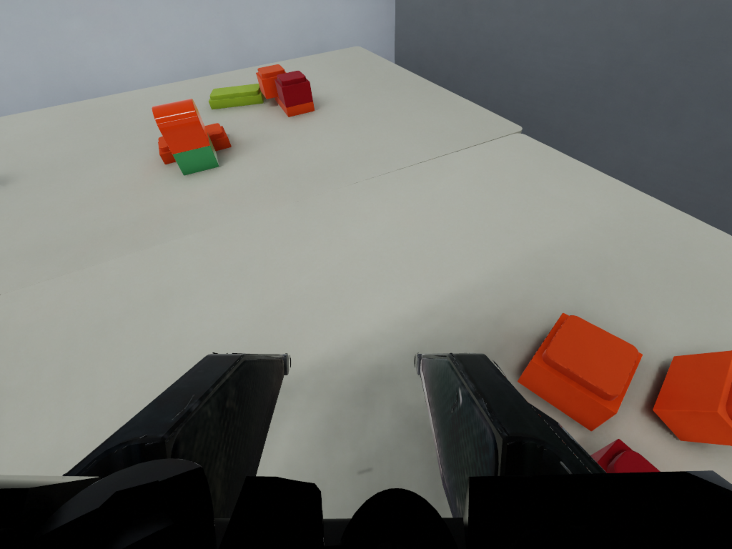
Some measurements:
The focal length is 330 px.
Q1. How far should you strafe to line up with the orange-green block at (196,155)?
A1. left by 143 mm

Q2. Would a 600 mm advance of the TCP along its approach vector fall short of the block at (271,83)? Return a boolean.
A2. false

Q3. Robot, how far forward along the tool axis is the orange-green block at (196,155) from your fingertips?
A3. 208 mm

